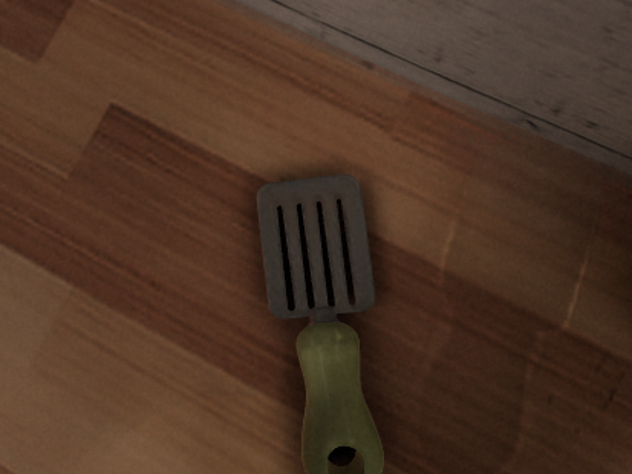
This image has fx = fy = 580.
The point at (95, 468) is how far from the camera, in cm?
17.7 centimetres
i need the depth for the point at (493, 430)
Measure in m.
0.186 metres
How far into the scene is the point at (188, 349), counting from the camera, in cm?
18.2 centimetres
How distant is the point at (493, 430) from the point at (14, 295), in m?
0.155 metres
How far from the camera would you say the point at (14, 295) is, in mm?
180 millimetres
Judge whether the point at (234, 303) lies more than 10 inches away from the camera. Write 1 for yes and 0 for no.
0
